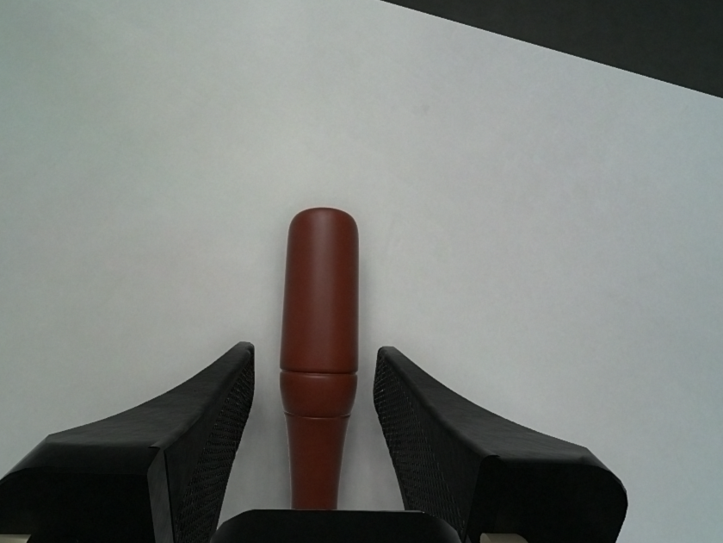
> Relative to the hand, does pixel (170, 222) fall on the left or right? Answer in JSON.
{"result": "left"}
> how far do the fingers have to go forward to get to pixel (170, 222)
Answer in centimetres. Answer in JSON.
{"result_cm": 5.0}
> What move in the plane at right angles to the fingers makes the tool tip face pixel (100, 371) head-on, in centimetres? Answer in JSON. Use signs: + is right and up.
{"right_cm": -9.3, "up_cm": -1.1}
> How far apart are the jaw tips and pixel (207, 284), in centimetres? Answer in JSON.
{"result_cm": 6.5}
